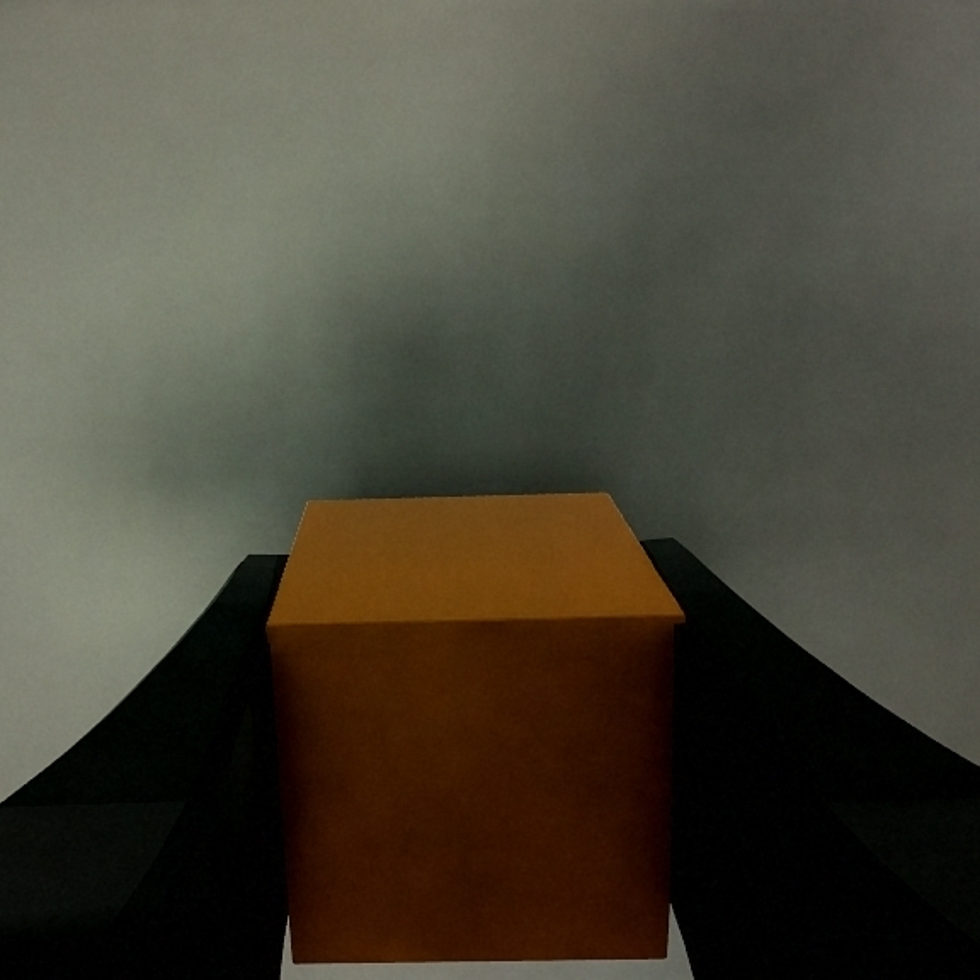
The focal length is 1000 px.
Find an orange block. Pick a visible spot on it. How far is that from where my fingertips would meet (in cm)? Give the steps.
Where the fingertips would meet: at (462, 601), depth ≈ 12.4 cm
Orange block: at (523, 827), depth ≈ 10.2 cm
Forward = object depth - fingertip depth = 10.2 - 12.4 = -2.2 cm
Right of the fingertips ≈ 0.5 cm
Down from the fingertips ≈ 2.1 cm
Distance = √(forward² + right² + down²) = √((-2.2)² + 0.5² + 2.1²) = 3.1 cm
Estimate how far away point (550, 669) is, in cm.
9.7
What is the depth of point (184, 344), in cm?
15.4
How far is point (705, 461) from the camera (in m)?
0.16
